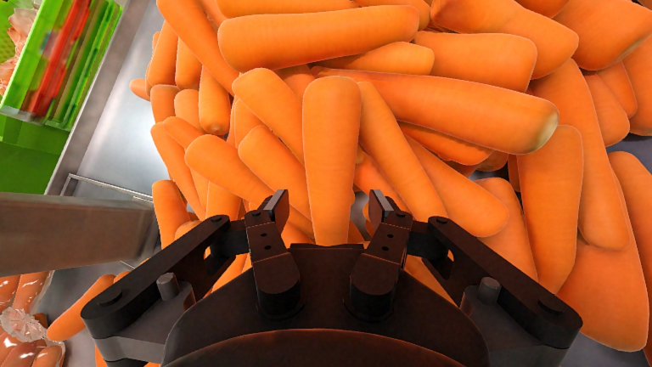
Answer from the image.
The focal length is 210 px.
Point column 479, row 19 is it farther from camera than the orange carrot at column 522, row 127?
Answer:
yes
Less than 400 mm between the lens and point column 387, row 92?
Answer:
yes
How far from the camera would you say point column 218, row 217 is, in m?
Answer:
It's roughly 0.104 m from the lens.
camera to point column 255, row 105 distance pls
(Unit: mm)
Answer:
Close to 180 mm.
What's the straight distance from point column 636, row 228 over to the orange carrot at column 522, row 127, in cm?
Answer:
16.2 cm
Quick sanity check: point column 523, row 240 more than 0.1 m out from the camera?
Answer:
yes
